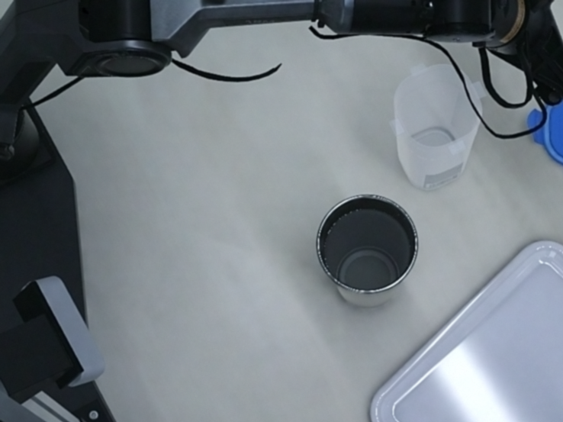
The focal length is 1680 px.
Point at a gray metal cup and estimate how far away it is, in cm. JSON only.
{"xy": [350, 233], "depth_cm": 153.2}
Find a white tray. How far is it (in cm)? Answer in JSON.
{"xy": [558, 397], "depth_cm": 161.9}
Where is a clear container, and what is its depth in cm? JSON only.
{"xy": [436, 96], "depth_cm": 158.8}
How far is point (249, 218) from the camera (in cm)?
165.5
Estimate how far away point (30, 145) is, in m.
1.575
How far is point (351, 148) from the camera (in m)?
1.670
